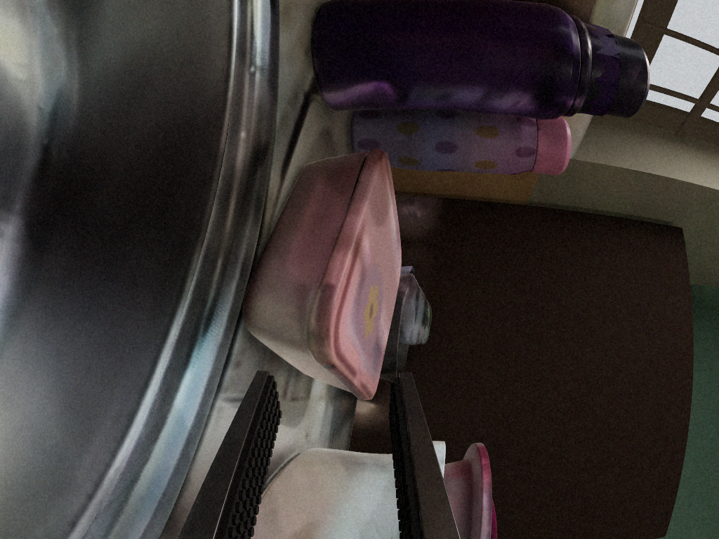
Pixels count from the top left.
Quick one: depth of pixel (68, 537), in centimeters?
6.5 cm

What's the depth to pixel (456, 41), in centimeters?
19.5 cm

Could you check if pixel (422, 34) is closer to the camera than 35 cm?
yes

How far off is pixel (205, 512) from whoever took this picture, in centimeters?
6.4 cm

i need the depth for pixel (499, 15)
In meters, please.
0.181 m

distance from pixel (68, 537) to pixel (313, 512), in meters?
0.153 m

